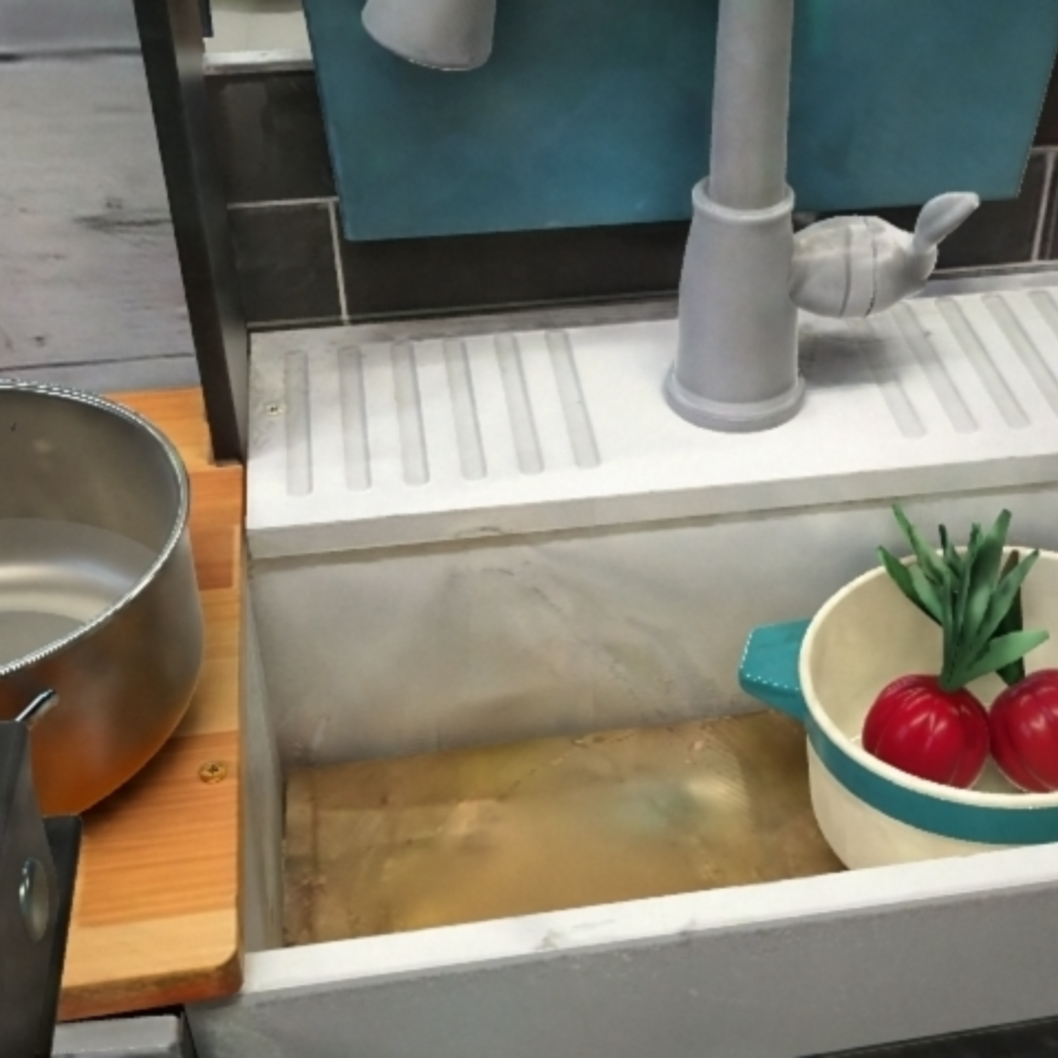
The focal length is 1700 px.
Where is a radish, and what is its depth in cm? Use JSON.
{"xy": [955, 752], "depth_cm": 52.9}
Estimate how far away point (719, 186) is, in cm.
52.5
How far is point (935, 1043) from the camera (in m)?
0.21
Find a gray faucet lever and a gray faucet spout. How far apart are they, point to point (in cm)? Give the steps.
Gray faucet lever: at (889, 263), depth: about 54.5 cm
Gray faucet spout: at (746, 78), depth: about 50.0 cm
Offset in the image plane: about 6.7 cm
Depth offset = 54.5 - 50.0 = 4.5 cm
Distance = sqrt(offset in the image plane^2 + depth offset^2) = sqrt(6.7^2 + 4.5^2) = 8.1 cm
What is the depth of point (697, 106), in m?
0.55
